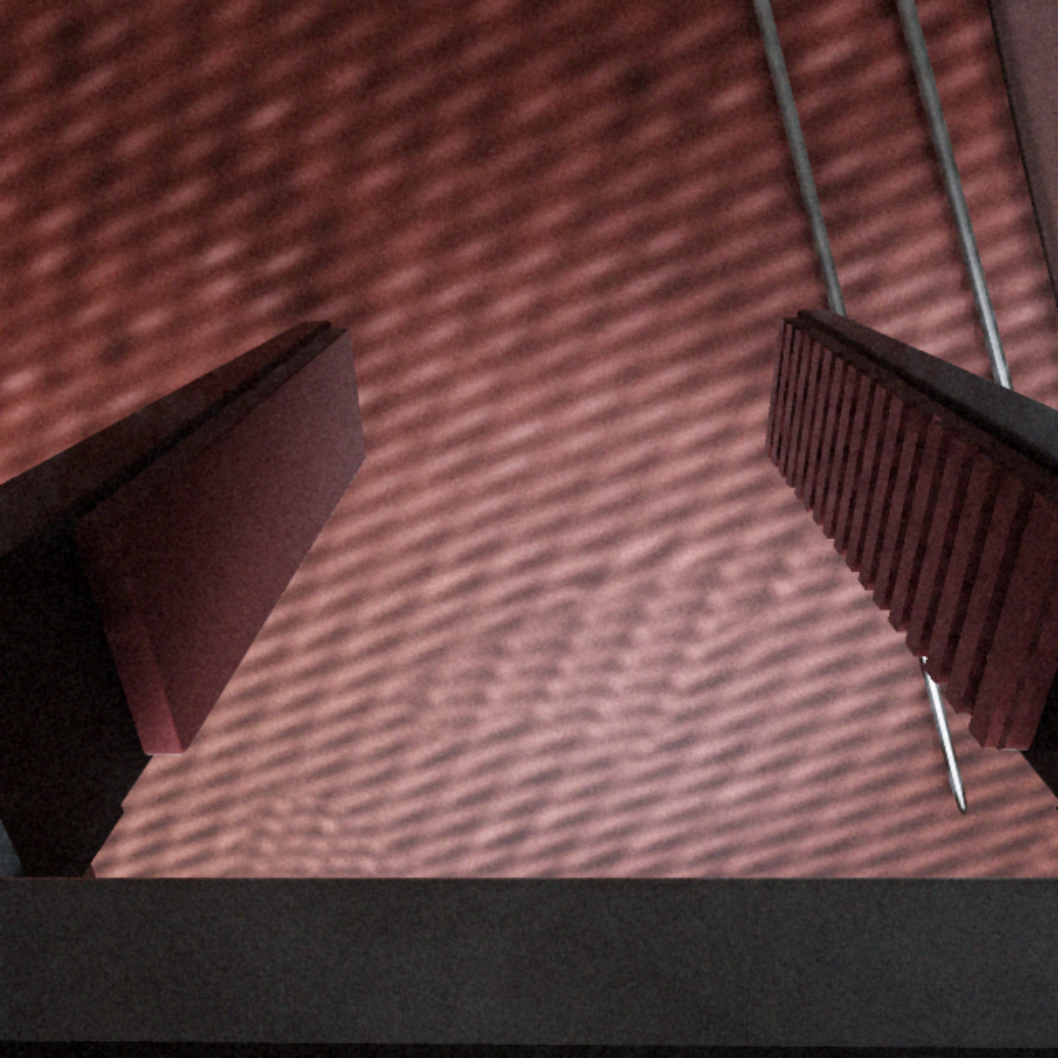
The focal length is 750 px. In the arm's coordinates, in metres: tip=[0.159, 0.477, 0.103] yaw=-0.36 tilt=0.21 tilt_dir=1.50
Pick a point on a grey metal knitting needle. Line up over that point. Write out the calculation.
Grey metal knitting needle: pixel (779, 83)
Going straight down, the gripper lands at: (566, 376)
Gap right in the picture ≈ 0.035 m
Gap up in the picture ≈ 0.046 m
Picture right, in the arm's axes = (cos(yaw), sin(yaw)) = (cos(-0.36), sin(-0.36)) = (0.936, -0.352)
Picture up, in the arm's axes = (-sin(yaw), cos(yaw)) = (0.352, 0.936)
Move = gap right × picture right + gap up × picture up = 0.035 × (0.936, -0.352) + 0.046 × (0.352, 0.936) = (0.049, 0.031) m
Goal = tip + move = (0.159, 0.477) + (0.049, 0.031) = (0.208, 0.508) m
Length of the move = √(0.049² + 0.031²) = 0.058 m
Lined up already (within 0.02 m)? 0.058 ≥ 0.02, so no
